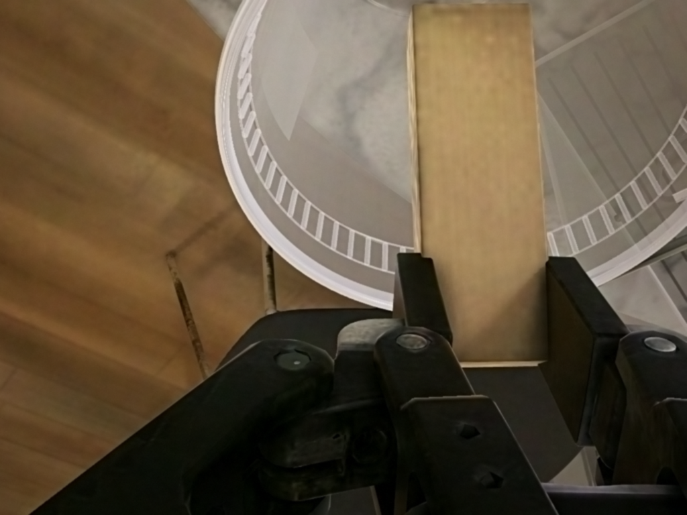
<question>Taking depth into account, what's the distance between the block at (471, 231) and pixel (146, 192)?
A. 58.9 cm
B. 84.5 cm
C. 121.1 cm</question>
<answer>C</answer>
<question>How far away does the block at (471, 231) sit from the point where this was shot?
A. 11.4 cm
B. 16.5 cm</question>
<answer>B</answer>
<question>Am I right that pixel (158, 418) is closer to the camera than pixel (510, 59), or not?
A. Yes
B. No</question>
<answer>A</answer>
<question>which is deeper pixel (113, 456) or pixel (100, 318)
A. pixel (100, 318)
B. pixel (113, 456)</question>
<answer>A</answer>
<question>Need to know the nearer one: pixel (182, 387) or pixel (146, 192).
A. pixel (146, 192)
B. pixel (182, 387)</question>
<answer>A</answer>
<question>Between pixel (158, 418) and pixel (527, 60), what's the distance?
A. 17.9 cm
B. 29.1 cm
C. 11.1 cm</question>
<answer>C</answer>
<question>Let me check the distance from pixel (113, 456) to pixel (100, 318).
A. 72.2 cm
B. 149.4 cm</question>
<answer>B</answer>
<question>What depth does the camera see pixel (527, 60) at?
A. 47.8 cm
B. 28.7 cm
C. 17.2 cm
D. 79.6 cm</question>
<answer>C</answer>
